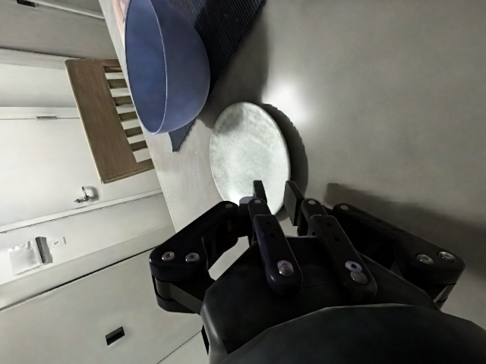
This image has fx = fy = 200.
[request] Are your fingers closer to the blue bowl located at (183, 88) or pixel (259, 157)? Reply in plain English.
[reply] closer: pixel (259, 157)
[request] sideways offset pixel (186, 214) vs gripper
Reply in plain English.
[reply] 14.8 cm to the left to line up with pixel (186, 214).
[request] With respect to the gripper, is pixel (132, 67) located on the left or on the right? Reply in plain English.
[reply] Left for pixel (132, 67).
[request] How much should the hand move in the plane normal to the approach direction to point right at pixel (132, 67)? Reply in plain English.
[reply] The in-plane displacement from the gripper axis to pixel (132, 67) amounts to 18.3 cm to the left and 11.5 cm up.
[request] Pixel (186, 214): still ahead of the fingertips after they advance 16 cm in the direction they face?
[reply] Yes
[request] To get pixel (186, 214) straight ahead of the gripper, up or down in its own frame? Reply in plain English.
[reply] To aim directly at pixel (186, 214), the end effector must shift, in its own frame, down.
